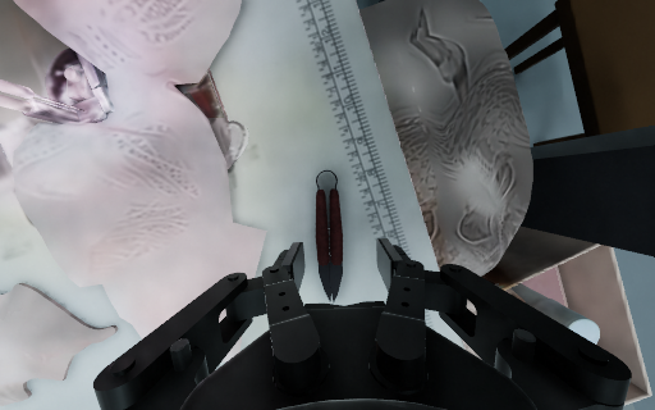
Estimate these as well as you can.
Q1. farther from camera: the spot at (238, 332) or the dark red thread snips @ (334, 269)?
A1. the dark red thread snips @ (334, 269)

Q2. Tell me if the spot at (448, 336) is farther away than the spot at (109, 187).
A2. yes

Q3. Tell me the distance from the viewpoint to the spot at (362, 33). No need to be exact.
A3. 16 cm

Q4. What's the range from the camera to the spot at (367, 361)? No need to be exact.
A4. 6 cm

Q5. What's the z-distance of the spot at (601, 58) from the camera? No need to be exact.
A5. 45 cm

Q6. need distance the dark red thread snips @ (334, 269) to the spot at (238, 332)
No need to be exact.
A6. 9 cm

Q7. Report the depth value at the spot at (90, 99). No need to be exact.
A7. 17 cm

